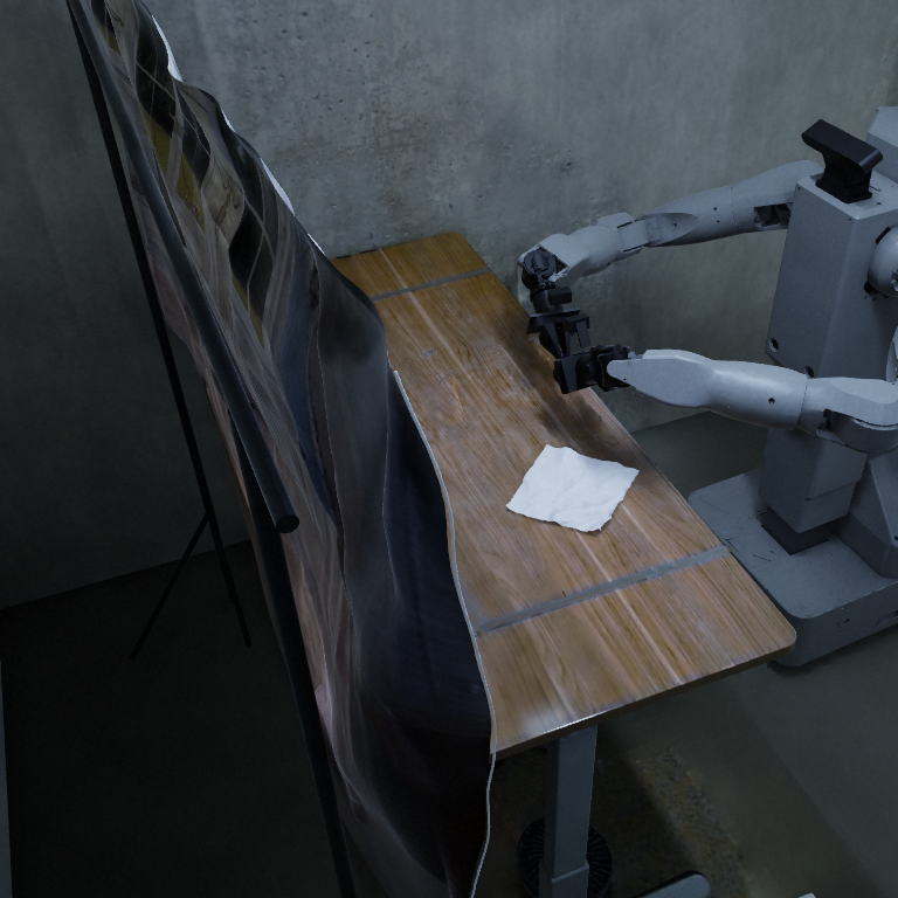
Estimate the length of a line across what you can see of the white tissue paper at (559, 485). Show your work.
Real span ≈ 18.2 cm
Edge pixels: (525, 475), (618, 503)
Apparent span = sqrt((618 - 525)^2 + (503 - 475)^2) = 97 px
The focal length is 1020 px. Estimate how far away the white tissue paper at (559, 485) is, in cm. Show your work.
Distance = focal length * real span / apparent span = 1020 * 18.2 / 97 = 191.4 cm
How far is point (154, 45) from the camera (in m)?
1.566
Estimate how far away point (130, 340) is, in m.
2.533
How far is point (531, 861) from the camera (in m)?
2.196
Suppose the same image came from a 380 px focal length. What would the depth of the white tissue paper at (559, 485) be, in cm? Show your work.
Distance = focal length * real span / apparent span = 380 * 18.2 / 97 = 71.3 cm
